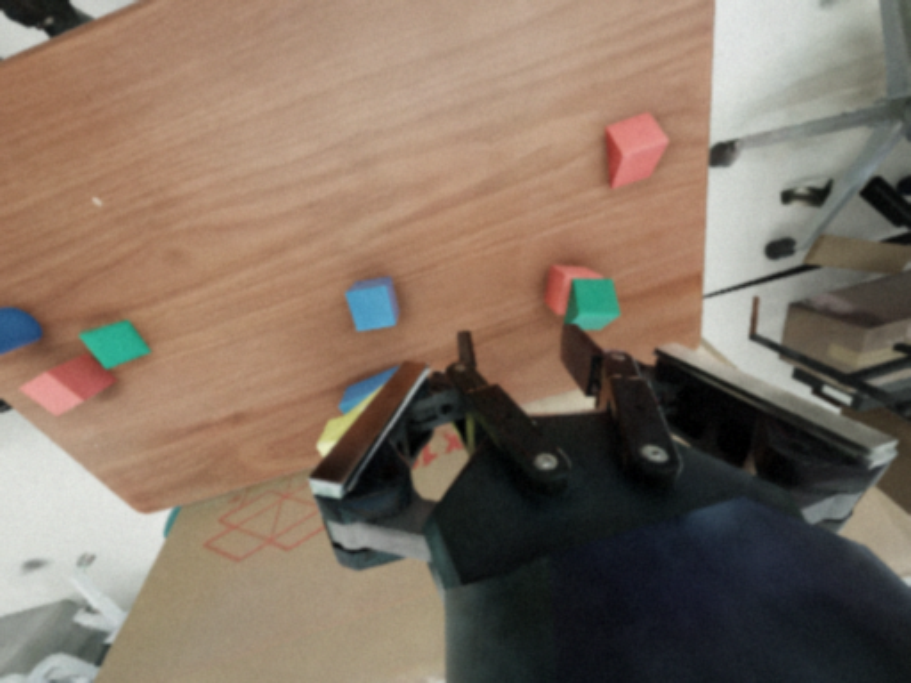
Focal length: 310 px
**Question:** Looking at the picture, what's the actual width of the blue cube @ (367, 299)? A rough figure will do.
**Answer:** Best guess: 3 centimeters.

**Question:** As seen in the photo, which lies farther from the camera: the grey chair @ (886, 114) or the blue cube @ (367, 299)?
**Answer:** The more distant is the grey chair.

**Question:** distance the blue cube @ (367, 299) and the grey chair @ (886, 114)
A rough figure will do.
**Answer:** I'd say 129 centimeters.

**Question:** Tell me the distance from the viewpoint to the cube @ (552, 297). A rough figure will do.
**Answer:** Depth: 24 centimeters.

